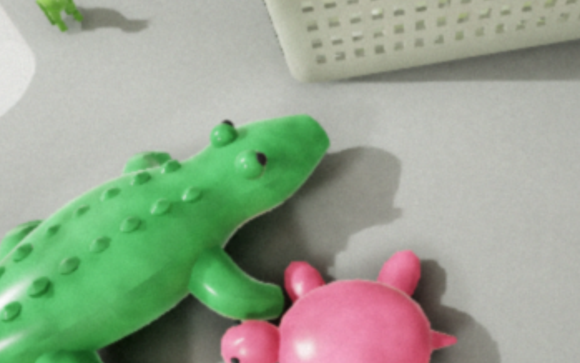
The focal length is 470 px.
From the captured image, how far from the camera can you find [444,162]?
0.645ft

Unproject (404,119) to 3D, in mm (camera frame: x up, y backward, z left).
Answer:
(27, -216, -52)

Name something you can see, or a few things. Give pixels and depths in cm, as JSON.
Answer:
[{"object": "green crocodile toy", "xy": [112, 252], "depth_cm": 14.7}, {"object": "small toy animal", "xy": [52, 0], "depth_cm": 28.8}]

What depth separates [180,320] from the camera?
170 millimetres

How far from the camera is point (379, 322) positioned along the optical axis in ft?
0.44

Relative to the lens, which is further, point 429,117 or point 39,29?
point 39,29

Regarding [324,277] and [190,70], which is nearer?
[324,277]

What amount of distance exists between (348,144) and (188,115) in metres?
0.08

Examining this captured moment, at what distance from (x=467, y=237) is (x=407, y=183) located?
0.03 metres

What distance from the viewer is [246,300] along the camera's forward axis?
0.15m

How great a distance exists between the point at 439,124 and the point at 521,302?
8.7 centimetres

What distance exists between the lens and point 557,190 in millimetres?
180

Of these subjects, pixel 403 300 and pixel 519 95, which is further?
pixel 519 95

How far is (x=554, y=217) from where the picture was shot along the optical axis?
17.3 cm

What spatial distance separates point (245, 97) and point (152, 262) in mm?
117

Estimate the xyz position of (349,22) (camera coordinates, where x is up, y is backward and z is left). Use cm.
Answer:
(6.7, -21.1, -2.6)

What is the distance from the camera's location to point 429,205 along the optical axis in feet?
0.60

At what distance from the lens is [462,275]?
0.16m
